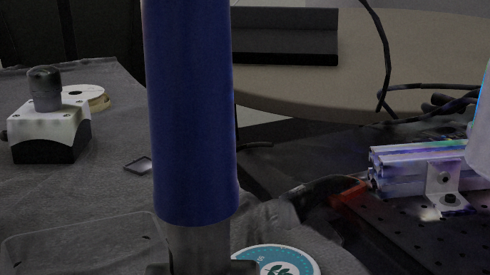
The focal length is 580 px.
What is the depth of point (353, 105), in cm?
92.6
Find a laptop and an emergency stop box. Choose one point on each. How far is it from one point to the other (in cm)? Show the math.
Laptop: at (269, 25), depth ≈ 134.6 cm
Emergency stop box: at (43, 130), depth ≈ 65.4 cm
Difference across the image ≈ 33.9 cm
Depth difference = 134.6 - 65.4 = 69.2 cm
Total distance = sqrt(difference across the image^2 + depth difference^2) = sqrt(33.9^2 + 69.2^2) = 77.1 cm
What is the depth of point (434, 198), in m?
0.55
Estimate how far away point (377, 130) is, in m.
0.77
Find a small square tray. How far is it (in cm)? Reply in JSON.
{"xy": [143, 166], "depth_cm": 66.0}
